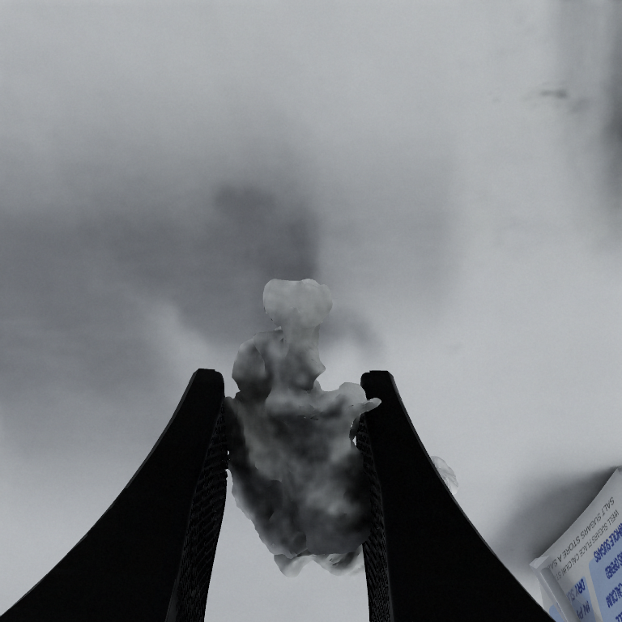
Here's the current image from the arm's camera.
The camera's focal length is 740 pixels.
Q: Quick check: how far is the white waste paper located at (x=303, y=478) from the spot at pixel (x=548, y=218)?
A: 3 in.
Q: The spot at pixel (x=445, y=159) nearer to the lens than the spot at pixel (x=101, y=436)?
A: Yes.
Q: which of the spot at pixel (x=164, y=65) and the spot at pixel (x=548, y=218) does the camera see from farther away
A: The spot at pixel (x=548, y=218).
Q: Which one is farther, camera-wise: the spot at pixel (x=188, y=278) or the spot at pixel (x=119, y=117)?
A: The spot at pixel (x=188, y=278).
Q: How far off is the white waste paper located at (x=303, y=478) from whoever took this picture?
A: 5 in.
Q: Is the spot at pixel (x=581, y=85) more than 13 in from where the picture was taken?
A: No.
